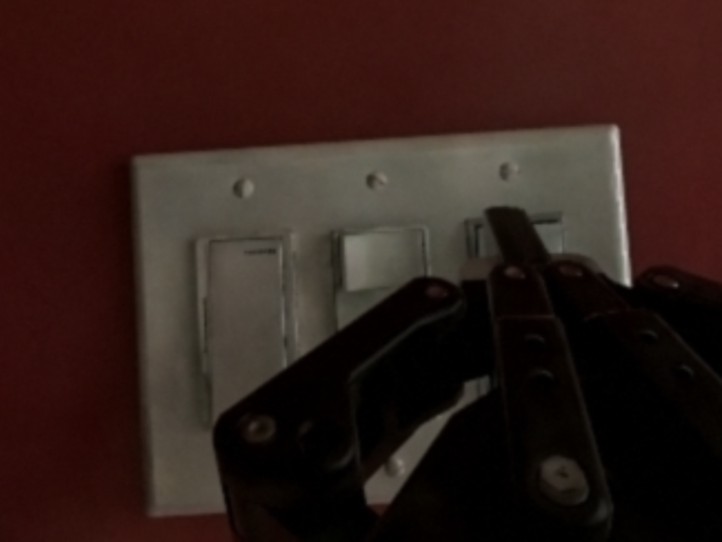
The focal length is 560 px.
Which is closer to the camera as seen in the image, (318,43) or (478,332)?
(478,332)

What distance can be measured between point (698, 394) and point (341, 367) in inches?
2.21

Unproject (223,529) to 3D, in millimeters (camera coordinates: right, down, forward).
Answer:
(-47, 85, 216)

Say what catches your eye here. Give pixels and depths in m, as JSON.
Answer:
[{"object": "switch", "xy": [374, 252], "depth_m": 0.190}]

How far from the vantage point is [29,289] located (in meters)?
0.21

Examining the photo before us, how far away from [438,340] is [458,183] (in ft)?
0.27

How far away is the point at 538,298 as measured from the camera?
0.12 metres

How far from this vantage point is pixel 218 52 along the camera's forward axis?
193 mm

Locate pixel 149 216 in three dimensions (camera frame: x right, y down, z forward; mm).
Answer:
(-72, -21, 196)

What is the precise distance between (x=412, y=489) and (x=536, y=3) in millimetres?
169

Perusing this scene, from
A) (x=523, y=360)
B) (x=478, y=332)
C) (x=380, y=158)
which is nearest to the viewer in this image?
(x=523, y=360)

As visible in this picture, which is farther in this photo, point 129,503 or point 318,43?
point 129,503

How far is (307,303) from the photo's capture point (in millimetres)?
197

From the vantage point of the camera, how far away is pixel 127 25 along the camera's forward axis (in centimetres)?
19.3

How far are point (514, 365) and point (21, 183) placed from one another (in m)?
0.19

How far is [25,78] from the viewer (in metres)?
0.20

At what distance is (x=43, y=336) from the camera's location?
210mm

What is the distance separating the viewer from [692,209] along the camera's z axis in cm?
19.3
